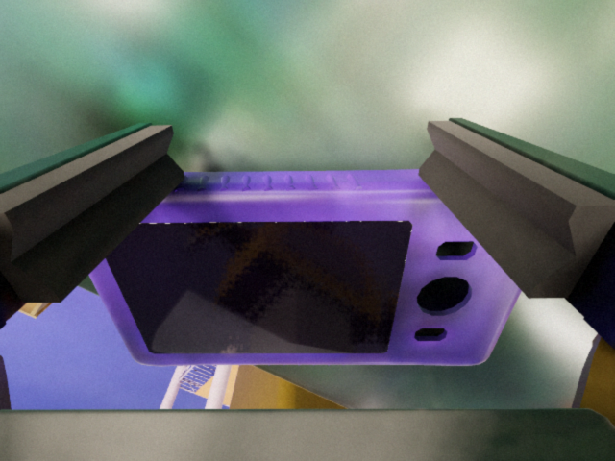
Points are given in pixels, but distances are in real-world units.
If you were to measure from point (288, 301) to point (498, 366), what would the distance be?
0.538 feet

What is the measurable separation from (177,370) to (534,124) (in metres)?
1.287

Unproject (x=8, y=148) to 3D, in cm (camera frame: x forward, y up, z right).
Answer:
(12.3, 3.5, -12.7)

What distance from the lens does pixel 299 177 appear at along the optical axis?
118 millimetres

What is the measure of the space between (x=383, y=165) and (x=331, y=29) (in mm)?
55

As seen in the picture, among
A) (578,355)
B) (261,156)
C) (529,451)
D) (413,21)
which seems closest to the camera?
(529,451)

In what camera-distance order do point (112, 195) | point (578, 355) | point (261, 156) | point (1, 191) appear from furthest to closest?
point (578, 355)
point (261, 156)
point (112, 195)
point (1, 191)

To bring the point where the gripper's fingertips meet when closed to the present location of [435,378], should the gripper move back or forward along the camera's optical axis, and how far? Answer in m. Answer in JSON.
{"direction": "forward", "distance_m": 0.082}

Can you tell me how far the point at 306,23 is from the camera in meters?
0.099

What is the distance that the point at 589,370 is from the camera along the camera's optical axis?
0.045 m

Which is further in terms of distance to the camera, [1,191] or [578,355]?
[578,355]

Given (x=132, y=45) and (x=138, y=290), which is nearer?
(x=132, y=45)

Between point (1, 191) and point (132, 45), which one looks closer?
point (1, 191)

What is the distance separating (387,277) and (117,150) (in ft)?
0.354

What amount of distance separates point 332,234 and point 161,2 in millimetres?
99

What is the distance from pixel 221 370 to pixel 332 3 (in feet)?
2.670

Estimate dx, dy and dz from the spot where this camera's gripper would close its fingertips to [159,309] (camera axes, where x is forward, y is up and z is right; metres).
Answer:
(0.015, -0.078, -0.069)

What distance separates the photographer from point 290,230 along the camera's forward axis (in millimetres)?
116

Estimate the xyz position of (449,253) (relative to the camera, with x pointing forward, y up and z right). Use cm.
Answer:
(14.9, -1.2, 7.3)

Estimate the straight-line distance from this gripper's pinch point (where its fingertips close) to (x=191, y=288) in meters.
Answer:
0.083

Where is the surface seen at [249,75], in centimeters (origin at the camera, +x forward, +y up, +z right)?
(10.8, 5.8, -2.2)

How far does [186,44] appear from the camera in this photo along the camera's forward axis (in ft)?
0.338

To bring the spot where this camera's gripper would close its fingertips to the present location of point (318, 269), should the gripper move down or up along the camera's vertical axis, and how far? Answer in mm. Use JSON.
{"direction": "down", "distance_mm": 56}

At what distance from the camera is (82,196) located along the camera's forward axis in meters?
0.065

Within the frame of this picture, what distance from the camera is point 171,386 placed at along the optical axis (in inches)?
41.48

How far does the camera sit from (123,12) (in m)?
0.098

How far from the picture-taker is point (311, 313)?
0.458ft
